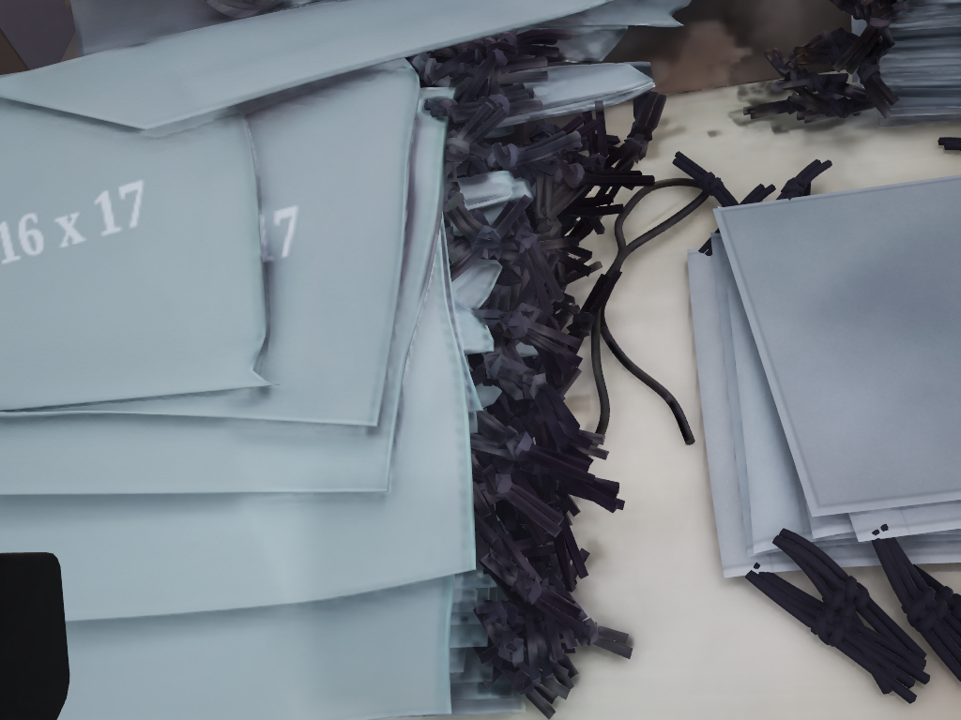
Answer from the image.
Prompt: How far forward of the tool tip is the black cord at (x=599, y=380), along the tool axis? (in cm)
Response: 31.3 cm

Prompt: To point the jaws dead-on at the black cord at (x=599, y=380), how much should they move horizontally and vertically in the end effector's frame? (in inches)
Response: right: 1.8 in / down: 1.6 in

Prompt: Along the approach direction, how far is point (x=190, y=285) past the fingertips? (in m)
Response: 0.233 m

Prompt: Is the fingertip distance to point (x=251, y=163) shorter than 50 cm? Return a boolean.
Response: true

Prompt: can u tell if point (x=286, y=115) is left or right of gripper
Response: left

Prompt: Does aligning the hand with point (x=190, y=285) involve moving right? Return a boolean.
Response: false

